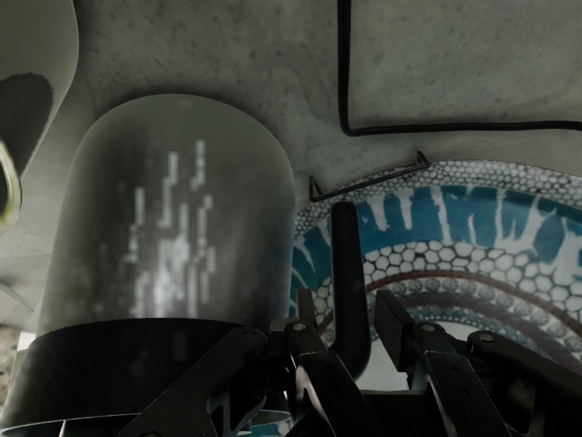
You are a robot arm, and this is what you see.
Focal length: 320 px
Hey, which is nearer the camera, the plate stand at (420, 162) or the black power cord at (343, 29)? black power cord
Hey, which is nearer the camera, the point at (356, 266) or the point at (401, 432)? point at (401, 432)
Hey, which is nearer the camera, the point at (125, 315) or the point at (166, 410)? point at (166, 410)
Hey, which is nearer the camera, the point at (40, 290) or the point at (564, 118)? point at (564, 118)
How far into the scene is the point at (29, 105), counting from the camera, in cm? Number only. 11.8
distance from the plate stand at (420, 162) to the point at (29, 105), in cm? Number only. 24.3
